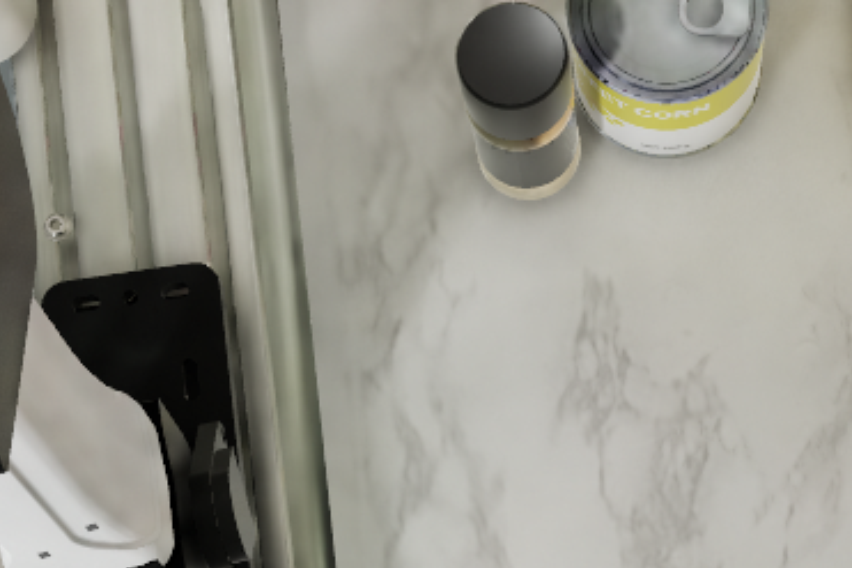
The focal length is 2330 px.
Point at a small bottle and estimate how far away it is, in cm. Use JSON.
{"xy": [504, 159], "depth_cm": 86.2}
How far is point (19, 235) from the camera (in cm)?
52.8
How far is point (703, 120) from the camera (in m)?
0.874
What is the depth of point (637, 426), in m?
0.894
